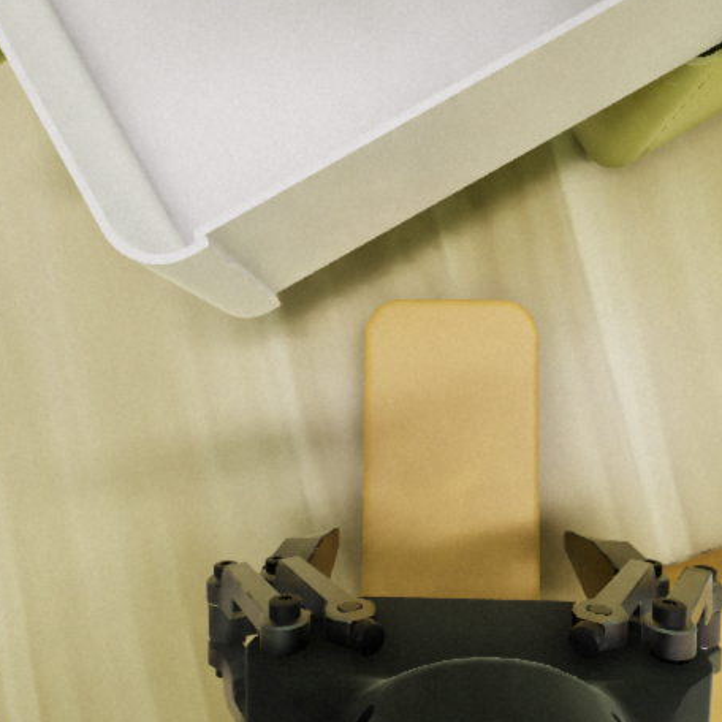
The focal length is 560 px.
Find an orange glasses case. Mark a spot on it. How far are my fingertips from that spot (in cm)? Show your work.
Where the fingertips would meet: pixel (451, 534), depth: about 22.9 cm
Orange glasses case: pixel (475, 532), depth: about 21.0 cm
Ahead = object depth - fingertip depth = 21.0 - 22.9 = -1.9 cm
Right of the fingertips: about 0.8 cm
Down from the fingertips: about -0.4 cm
Total distance = sqrt(ahead^2 + right^2 + down^2) = sqrt((-1.9)^2 + 0.8^2 + (-0.4)^2) = 2.1 cm
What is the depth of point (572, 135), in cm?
25.1
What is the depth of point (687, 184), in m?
0.250
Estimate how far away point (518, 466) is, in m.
0.211
